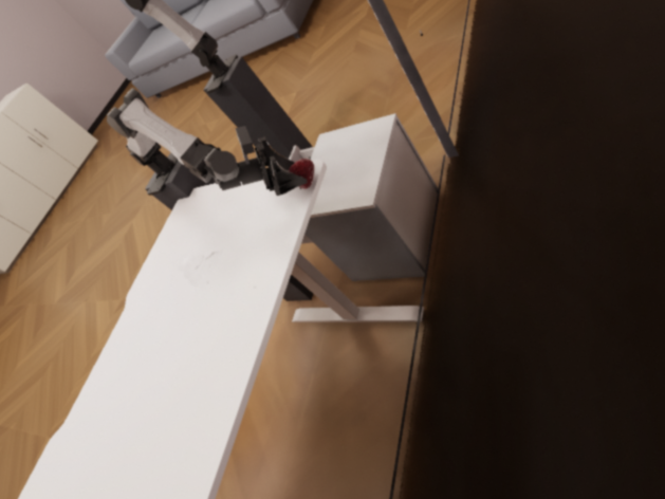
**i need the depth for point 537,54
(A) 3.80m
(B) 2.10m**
(B) 2.10m

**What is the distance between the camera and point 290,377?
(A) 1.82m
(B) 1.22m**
(A) 1.82m

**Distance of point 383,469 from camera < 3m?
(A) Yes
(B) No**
(A) Yes

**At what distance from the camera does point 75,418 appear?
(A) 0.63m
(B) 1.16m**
(B) 1.16m

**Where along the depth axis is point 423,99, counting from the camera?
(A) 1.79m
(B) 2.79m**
(A) 1.79m

